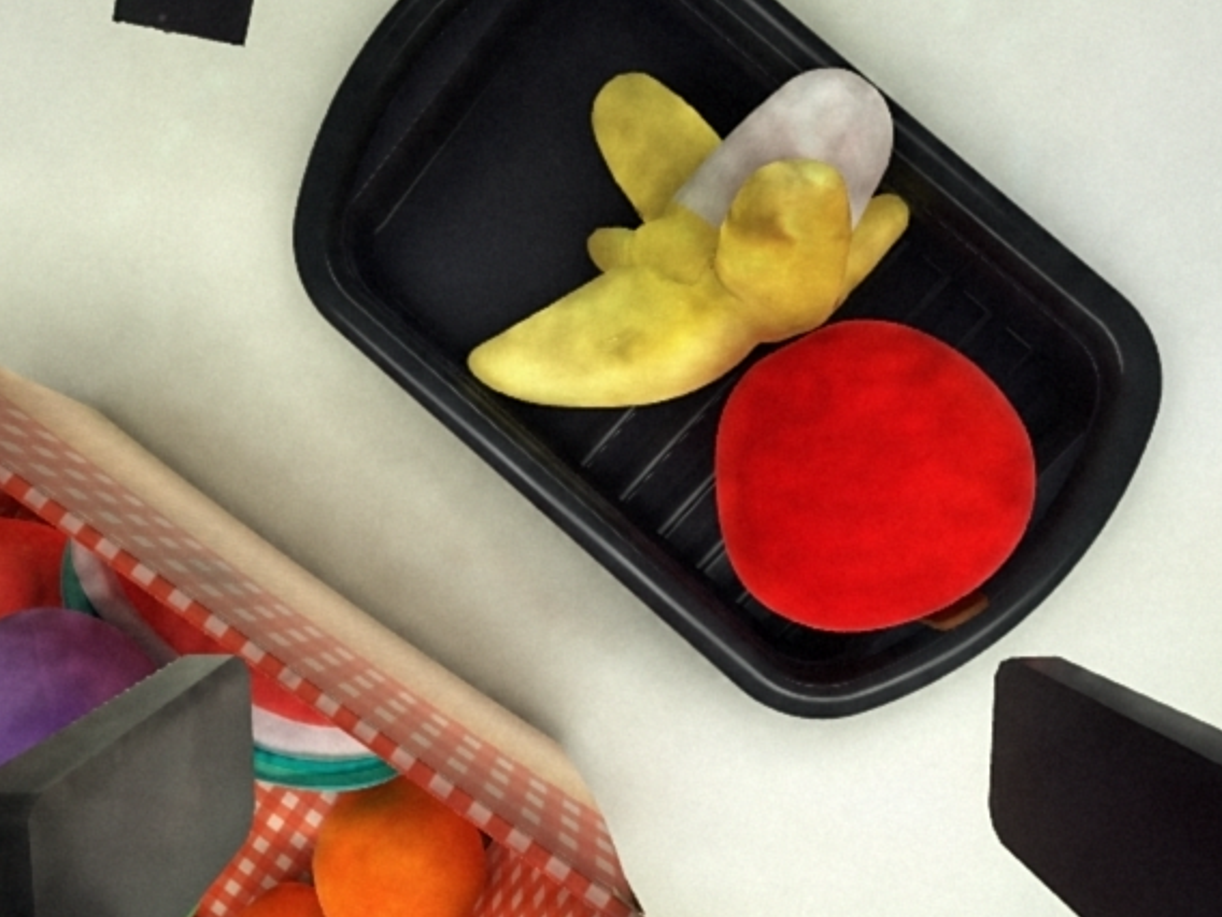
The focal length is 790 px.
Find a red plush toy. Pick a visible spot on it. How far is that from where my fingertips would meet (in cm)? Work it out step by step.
Where the fingertips would meet: at (613, 699), depth ≈ 10.5 cm
Red plush toy: at (917, 500), depth ≈ 17.1 cm
Forward = object depth - fingertip depth = 17.1 - 10.5 = 6.6 cm
Right of the fingertips ≈ 7.0 cm
Down from the fingertips ≈ -2.8 cm
Total distance = √(forward² + right² + down²) = √(6.6² + 7.0² + (-2.8)²) = 10.0 cm
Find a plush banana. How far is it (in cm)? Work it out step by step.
Location: (700, 311)
Edge pixels: (684, 103), (690, 391)
Apparent span = √((690 - 684)² + (391 - 103)²) = 288 px
Actual span ≈ 8.1 cm
Distance = focal length × actual span / apparent span = 790 × 8.1 / 288 = 22.2 cm
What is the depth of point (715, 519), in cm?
26.2
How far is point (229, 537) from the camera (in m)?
0.252
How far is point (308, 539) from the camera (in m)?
0.282
